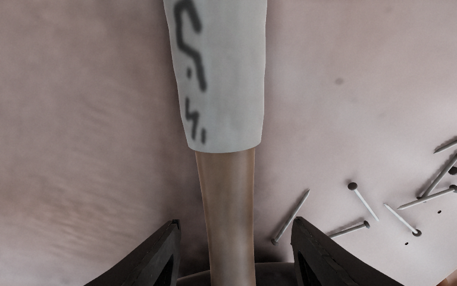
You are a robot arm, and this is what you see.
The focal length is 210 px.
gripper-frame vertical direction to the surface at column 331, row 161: Up
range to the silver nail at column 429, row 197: 11.6 centimeters
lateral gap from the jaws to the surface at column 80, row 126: Left 6.3 centimeters
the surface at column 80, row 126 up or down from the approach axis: Up
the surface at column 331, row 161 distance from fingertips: 5.8 centimeters
